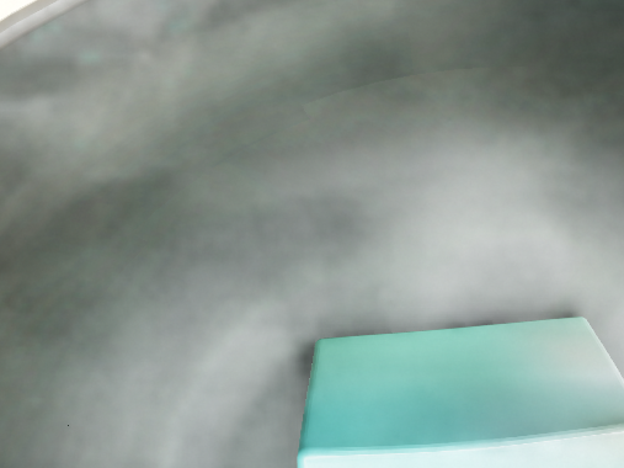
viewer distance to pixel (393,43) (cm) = 10
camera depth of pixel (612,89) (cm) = 11
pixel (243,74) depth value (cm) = 10
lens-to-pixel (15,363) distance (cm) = 12
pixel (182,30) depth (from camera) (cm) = 8
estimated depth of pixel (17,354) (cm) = 12
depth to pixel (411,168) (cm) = 12
